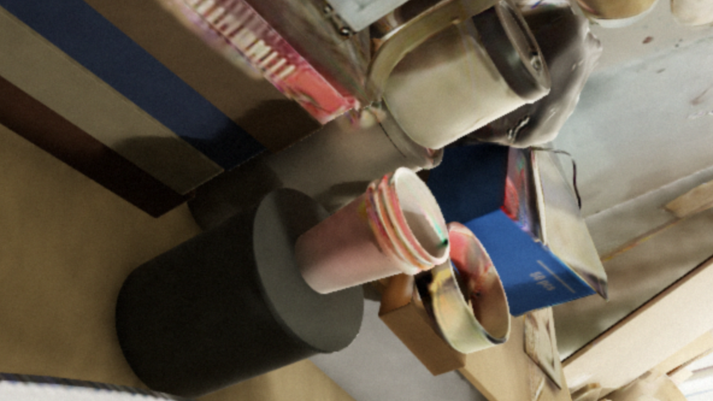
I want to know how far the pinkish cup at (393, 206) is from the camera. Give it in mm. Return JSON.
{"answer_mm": 284}

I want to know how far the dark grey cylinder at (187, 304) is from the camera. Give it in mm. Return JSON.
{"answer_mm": 315}

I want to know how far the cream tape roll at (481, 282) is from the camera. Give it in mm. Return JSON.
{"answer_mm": 408}

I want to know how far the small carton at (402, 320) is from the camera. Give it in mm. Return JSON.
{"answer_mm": 353}

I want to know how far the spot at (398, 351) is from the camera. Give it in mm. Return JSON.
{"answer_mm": 450}

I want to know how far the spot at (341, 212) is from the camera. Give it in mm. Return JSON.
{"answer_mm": 308}

